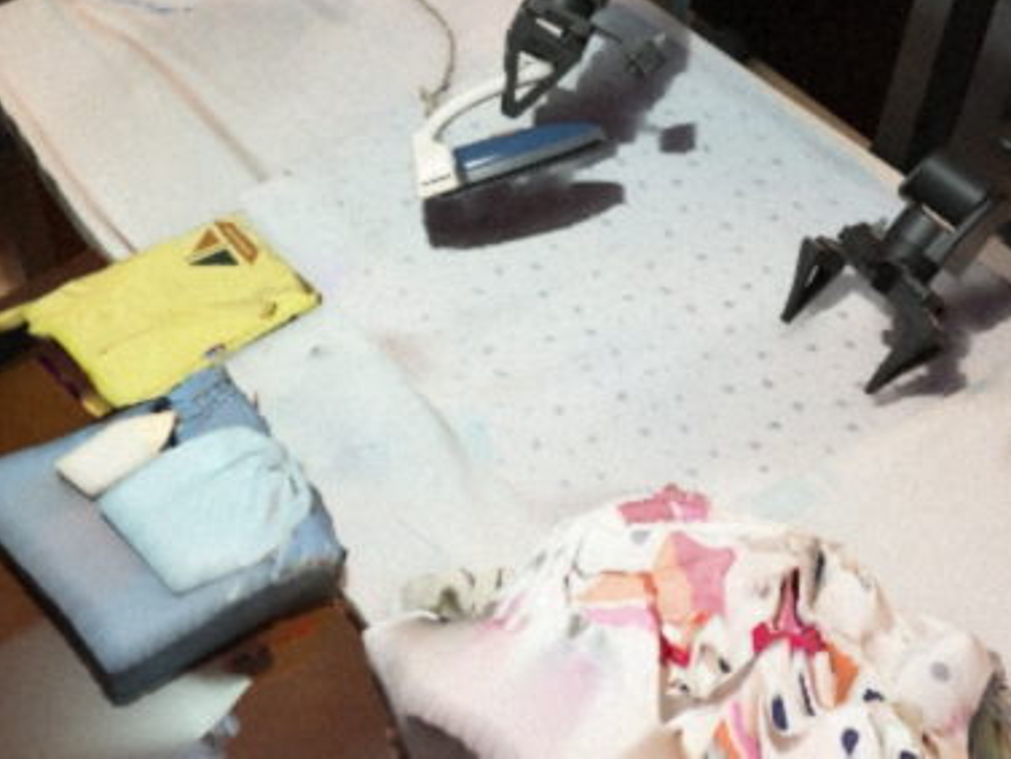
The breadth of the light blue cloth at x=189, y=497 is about 0.14 m.
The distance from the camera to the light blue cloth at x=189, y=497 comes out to 1.17 m.
